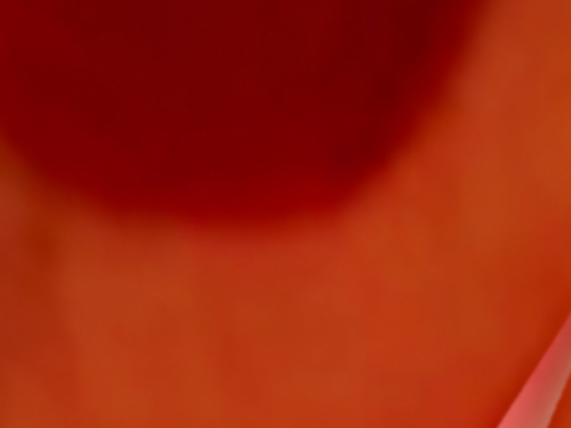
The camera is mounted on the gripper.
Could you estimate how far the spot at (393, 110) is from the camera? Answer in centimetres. About 9.0 centimetres.
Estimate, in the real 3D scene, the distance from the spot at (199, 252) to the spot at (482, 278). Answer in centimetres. About 2.1 centimetres.
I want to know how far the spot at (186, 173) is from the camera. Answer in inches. About 3.7 inches.
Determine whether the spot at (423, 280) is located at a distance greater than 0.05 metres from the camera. Yes.
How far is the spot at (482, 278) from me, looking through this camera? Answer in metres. About 0.093 metres.
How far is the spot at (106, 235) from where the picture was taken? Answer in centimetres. About 9.5 centimetres.
